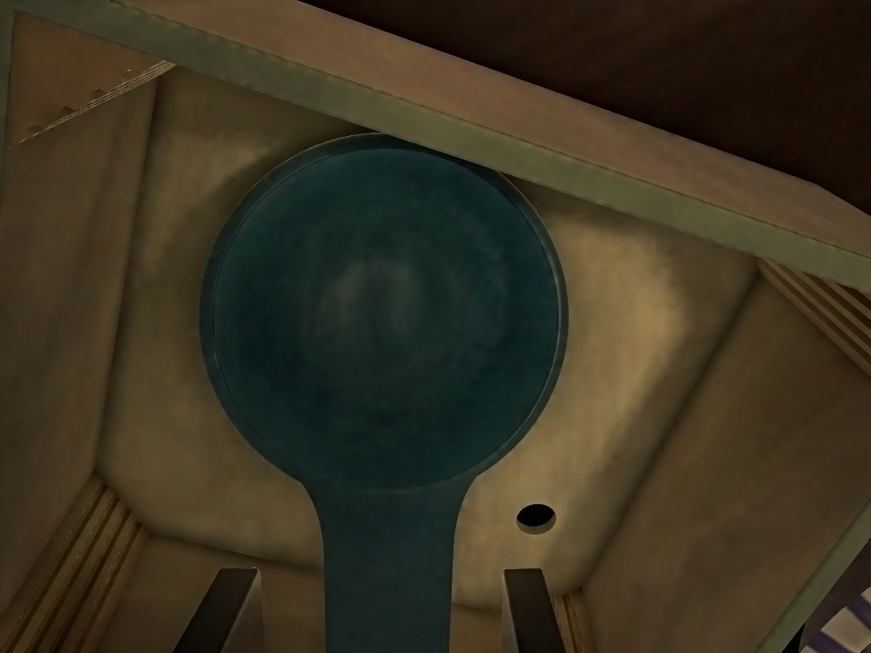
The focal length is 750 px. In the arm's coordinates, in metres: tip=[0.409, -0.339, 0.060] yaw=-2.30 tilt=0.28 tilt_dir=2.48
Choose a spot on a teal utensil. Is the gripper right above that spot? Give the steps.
Teal utensil: pixel (446, 290)
Where the gripper would land: (390, 469)
Offset right in the picture: about 0.013 m
Offset up in the picture: about 0.049 m
Picture right, in the arm's axes = (cos(yaw), sin(yaw)) = (cos(-2.30), sin(-2.30)) = (-0.666, -0.746)
Picture up, in the arm's axes = (-sin(yaw), cos(yaw)) = (0.746, -0.666)
Move = offset right * picture right + offset up * picture up = 0.013 * (-0.666, -0.746) + 0.049 * (0.746, -0.666) = (0.028, -0.042) m
New position = tip + move = (0.409, -0.339) + (0.028, -0.042) = (0.437, -0.381) m
Length of the move = sqrt(0.028^2 + (-0.042)^2) = 0.050 m
Lined up (within 0.02 m)? 0.050 >= 0.02, so no
